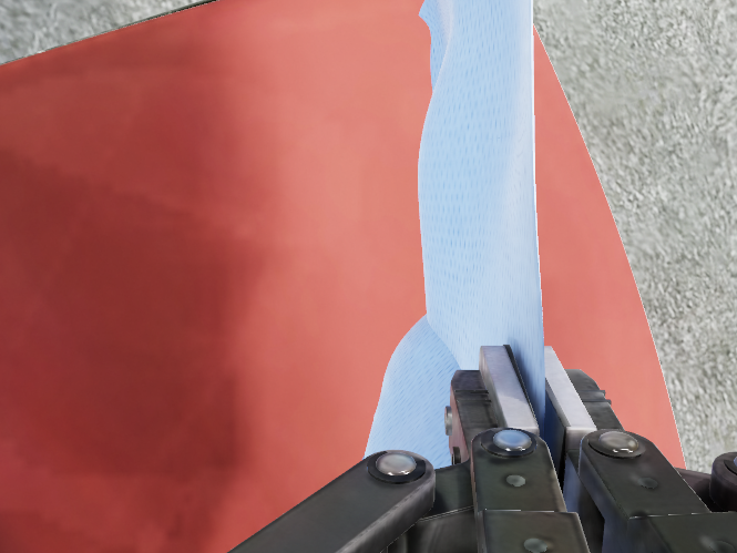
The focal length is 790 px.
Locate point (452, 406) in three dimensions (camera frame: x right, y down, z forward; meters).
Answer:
(0.016, 0.025, 0.152)

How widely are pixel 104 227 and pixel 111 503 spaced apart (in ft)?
0.508

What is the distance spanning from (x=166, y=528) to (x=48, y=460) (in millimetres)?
76

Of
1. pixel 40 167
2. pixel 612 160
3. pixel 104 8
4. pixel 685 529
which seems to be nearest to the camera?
pixel 685 529

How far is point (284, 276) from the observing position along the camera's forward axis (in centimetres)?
45.3

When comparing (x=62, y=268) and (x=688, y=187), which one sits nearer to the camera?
(x=62, y=268)

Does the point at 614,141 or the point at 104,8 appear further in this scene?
the point at 614,141

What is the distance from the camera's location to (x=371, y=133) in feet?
1.471

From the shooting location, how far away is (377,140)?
450 millimetres

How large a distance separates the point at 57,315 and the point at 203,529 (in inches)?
5.77

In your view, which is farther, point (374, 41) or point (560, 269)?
point (560, 269)

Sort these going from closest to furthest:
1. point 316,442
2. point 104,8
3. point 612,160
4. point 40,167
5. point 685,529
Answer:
point 685,529, point 40,167, point 316,442, point 104,8, point 612,160

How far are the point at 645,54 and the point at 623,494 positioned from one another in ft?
3.331

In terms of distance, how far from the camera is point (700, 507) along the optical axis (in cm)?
10.7

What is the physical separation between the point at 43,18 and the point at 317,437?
61.3 cm

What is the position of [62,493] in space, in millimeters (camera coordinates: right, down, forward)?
(-170, 121, 442)

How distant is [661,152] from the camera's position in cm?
102.4

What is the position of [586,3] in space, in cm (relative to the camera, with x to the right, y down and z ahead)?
(27.7, -34.6, 99.7)

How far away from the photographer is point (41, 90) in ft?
1.396

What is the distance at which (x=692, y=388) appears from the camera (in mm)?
1036

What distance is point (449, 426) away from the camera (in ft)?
0.499

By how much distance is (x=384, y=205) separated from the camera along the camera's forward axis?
1.498 ft

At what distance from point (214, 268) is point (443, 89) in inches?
8.94
